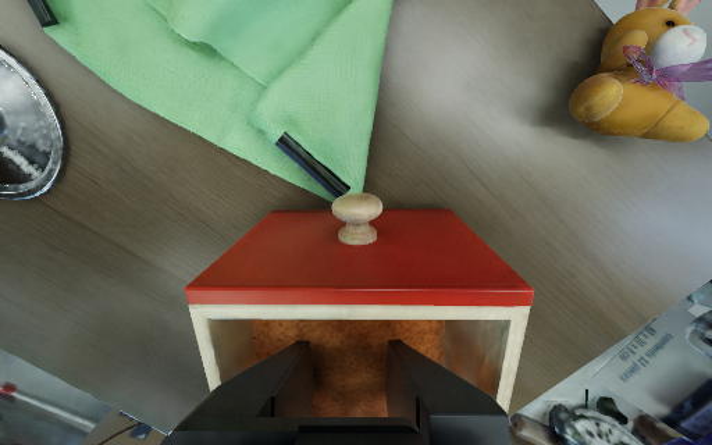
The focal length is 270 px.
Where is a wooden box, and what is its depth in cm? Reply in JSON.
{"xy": [447, 267], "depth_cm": 9.8}
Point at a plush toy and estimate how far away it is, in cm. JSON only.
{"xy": [630, 59], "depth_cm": 11.2}
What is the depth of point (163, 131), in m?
0.166
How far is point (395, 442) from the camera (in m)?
0.060
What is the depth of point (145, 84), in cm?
15.3
